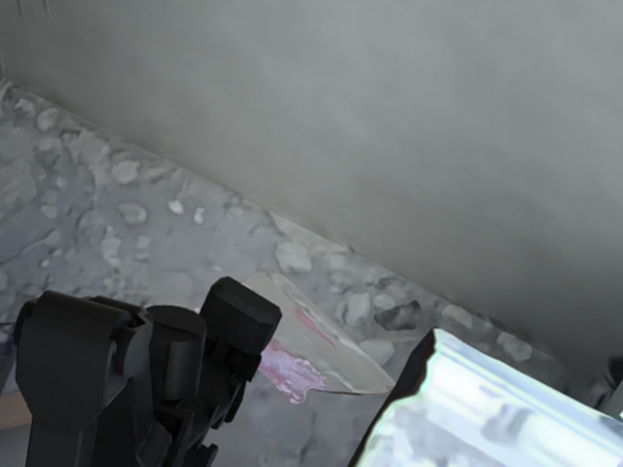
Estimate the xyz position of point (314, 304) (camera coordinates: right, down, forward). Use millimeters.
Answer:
(3, 64, 2290)

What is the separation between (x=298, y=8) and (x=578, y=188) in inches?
11.23

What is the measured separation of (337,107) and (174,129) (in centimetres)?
24.9

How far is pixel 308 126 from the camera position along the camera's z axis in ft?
7.524

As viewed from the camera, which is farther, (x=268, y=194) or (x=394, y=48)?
(x=268, y=194)

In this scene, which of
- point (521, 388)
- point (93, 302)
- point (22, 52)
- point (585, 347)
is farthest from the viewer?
point (22, 52)

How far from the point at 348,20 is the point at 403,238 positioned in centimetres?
29.3

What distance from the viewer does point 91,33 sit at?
2.384m

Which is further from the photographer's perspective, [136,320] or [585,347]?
[585,347]

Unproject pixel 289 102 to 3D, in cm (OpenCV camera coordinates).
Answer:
(-2.0, -11.9, 227.9)

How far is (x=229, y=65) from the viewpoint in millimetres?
2290

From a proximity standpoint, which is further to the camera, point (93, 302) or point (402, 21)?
point (402, 21)

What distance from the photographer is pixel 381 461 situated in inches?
74.96

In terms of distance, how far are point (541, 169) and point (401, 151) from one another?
0.509 ft

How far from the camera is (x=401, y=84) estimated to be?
215.5cm

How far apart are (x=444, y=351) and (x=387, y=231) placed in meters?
0.433

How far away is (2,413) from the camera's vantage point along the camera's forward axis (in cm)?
230.0

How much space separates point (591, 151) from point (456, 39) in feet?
0.477

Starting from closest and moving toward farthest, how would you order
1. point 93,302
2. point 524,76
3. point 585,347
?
point 93,302 → point 524,76 → point 585,347

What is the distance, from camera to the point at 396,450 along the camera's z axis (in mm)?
1908

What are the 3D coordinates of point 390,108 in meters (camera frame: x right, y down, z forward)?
(0.069, -0.109, 2.193)

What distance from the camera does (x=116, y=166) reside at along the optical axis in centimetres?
247.6

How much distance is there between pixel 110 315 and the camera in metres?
1.740
